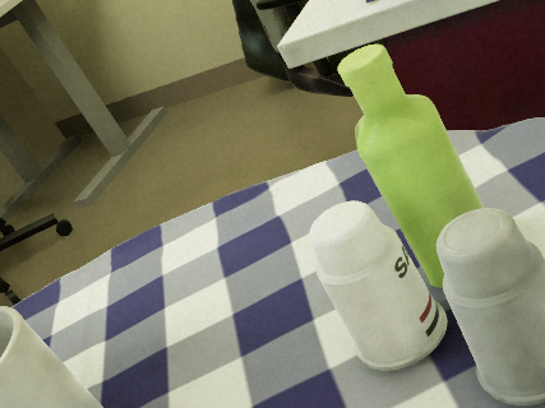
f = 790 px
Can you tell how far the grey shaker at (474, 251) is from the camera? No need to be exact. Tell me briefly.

Around 27 centimeters.

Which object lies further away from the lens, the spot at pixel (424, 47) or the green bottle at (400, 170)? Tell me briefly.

The spot at pixel (424, 47) is further away.

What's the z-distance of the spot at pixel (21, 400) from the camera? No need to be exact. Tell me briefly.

That's 33 centimeters.

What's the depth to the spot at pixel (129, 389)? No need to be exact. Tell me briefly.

The camera is 44 centimeters from the spot at pixel (129, 389).

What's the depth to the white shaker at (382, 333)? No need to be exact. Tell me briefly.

34 centimeters, roughly.

